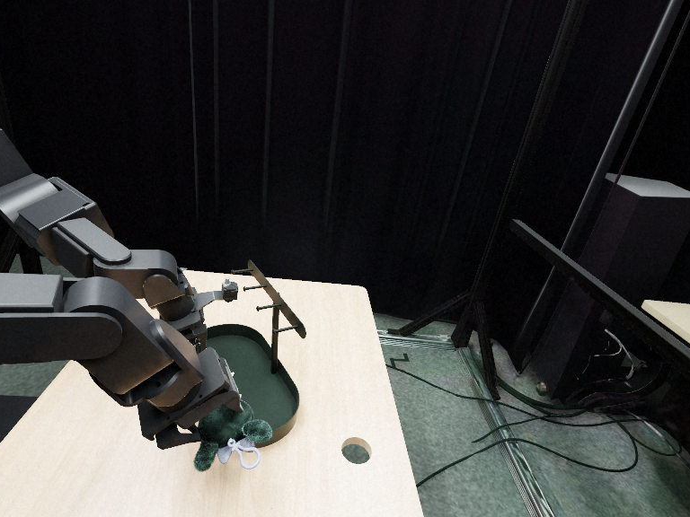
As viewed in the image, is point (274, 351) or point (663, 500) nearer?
point (274, 351)

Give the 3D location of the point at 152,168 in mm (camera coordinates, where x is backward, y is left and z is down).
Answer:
(-2020, 1001, -469)

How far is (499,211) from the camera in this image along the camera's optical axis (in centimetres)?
166.5

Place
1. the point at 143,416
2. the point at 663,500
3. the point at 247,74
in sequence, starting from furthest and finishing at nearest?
the point at 247,74
the point at 663,500
the point at 143,416

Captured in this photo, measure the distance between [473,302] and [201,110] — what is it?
63.10 inches

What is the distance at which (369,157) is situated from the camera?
71.34 inches

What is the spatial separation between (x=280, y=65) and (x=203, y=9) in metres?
0.416

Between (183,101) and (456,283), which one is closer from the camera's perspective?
(183,101)

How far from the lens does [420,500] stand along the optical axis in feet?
4.027

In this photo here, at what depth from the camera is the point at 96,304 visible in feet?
1.106

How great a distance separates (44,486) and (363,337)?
59.4cm

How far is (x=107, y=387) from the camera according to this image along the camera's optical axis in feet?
1.216

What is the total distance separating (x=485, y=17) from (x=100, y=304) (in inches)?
70.00

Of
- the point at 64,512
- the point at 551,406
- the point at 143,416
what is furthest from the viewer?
the point at 551,406

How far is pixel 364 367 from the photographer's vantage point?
0.804 metres

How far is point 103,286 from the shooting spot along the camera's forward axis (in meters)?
0.368

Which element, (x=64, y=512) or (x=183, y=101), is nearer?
(x=64, y=512)

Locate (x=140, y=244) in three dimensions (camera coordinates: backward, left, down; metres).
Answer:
(-2.177, 1.144, -0.077)

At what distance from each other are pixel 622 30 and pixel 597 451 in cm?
162.3

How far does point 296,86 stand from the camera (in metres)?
1.782

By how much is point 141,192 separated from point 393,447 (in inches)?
77.16

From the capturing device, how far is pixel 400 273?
2.049m

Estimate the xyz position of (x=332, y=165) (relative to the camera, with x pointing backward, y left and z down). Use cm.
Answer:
(-183.1, 5.6, -44.1)
